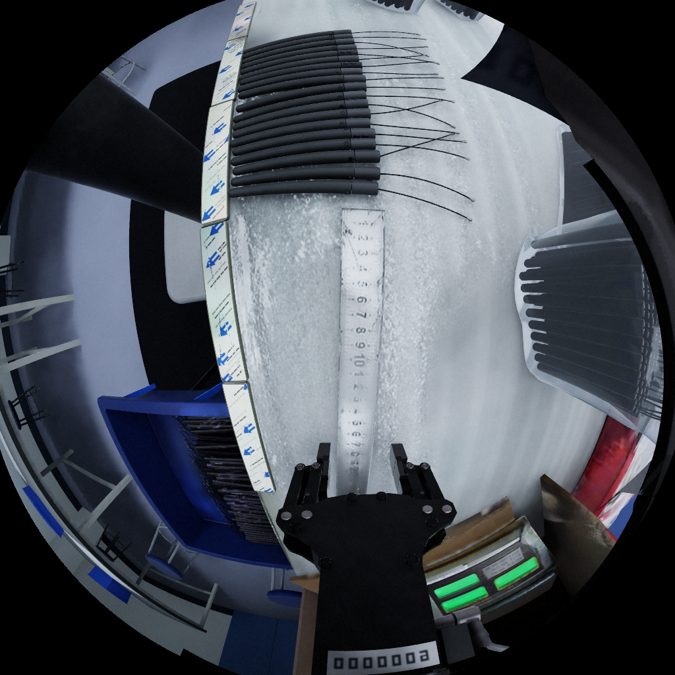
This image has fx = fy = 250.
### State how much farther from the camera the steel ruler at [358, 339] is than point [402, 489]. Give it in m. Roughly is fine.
0.04 m.

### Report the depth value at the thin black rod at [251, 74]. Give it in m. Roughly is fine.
0.11 m.

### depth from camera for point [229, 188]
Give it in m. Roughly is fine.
0.14 m.

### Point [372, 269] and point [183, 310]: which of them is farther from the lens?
Point [183, 310].

